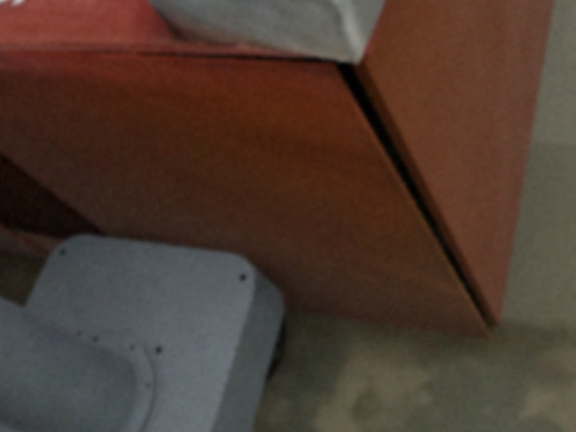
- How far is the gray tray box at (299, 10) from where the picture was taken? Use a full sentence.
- The picture puts the gray tray box at (299, 10) at a depth of 797 mm.
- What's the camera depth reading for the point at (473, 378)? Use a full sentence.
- Relative to the camera, the point at (473, 378) sits at a depth of 1645 mm.
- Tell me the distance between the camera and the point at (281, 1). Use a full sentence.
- The point at (281, 1) sits 799 mm from the camera.
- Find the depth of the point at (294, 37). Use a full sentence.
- The camera's distance to the point at (294, 37) comes out to 844 mm.
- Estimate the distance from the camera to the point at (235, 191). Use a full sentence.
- The point at (235, 191) is at a depth of 1289 mm.
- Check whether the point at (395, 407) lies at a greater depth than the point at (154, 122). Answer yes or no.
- yes
